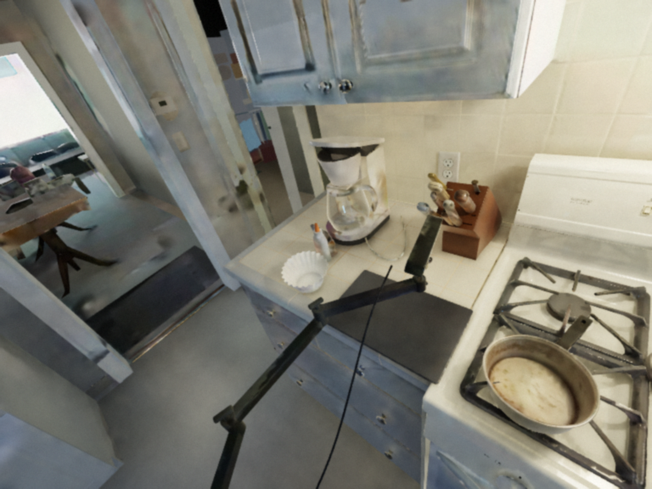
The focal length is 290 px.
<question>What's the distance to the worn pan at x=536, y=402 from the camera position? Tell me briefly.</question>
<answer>About 513 mm from the camera.</answer>
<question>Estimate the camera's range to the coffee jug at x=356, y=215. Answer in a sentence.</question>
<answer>It's 944 mm away.</answer>
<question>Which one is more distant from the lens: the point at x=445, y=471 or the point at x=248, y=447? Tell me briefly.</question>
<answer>The point at x=248, y=447, I'd say.</answer>
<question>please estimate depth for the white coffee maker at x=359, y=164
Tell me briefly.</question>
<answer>Estimated at 891 mm.</answer>
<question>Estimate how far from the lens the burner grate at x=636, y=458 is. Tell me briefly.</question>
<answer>448 mm, roughly.</answer>
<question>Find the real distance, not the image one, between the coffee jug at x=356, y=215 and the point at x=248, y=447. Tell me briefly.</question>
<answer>About 1275 mm apart.</answer>
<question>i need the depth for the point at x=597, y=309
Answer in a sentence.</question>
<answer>It's roughly 696 mm from the lens.</answer>
